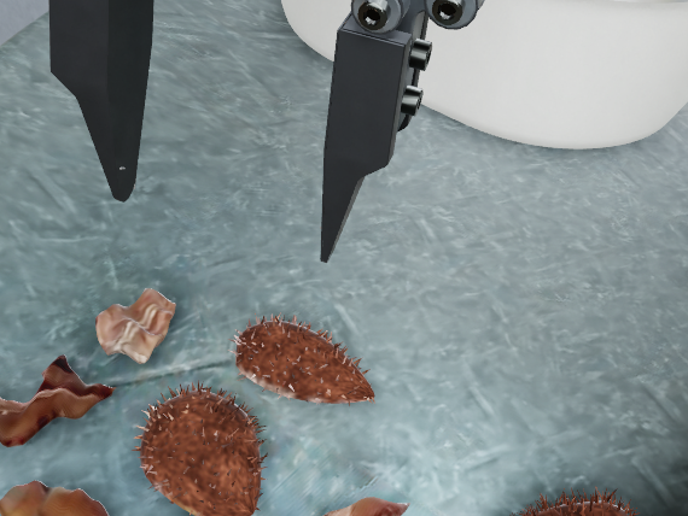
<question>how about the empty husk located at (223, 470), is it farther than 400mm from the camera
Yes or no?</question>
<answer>no</answer>
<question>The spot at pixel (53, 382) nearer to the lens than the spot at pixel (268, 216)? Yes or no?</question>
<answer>yes</answer>
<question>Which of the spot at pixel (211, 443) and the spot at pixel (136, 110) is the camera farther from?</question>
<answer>the spot at pixel (211, 443)</answer>
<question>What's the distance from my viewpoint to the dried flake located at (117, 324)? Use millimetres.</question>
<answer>319mm</answer>
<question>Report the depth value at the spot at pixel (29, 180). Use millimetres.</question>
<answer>379mm</answer>
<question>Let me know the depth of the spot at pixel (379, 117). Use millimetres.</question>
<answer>202mm</answer>
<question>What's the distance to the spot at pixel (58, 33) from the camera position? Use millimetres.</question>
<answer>212mm</answer>
